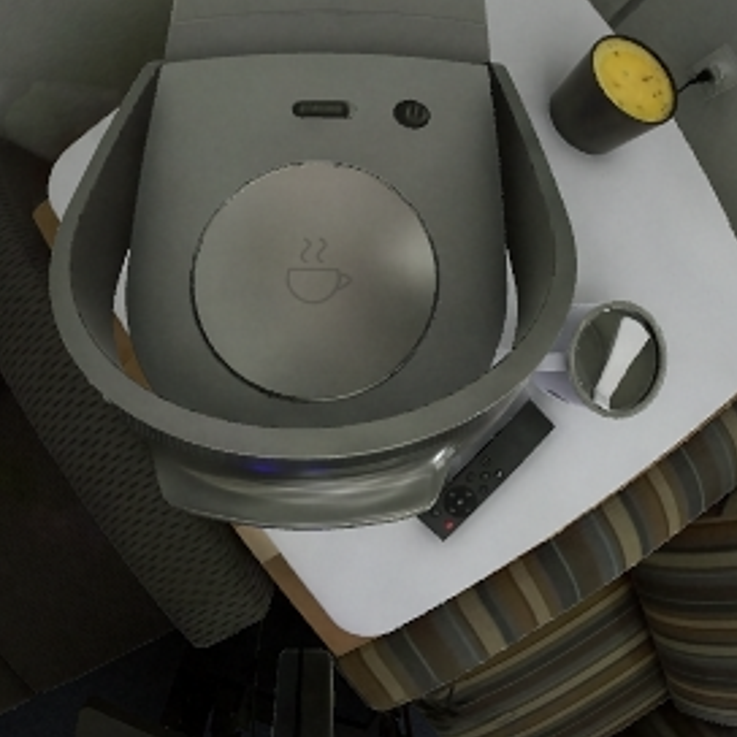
The separation between the fingertips and the gray coffee maker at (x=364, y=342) measures 0.081 m.
The sideways correction needed to align the end effector with the black remote control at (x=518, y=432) is 0.171 m to the right.
Relative to the end effector, the point at (x=483, y=562) falls on the right.
Lining my fingers up with the point at (x=207, y=331) takes a sideways move of 0.025 m to the left.
The lateral correction needed for the point at (x=483, y=532) is to the right.
From where the picture was taken, the point at (x=483, y=532) is about 0.474 m away.
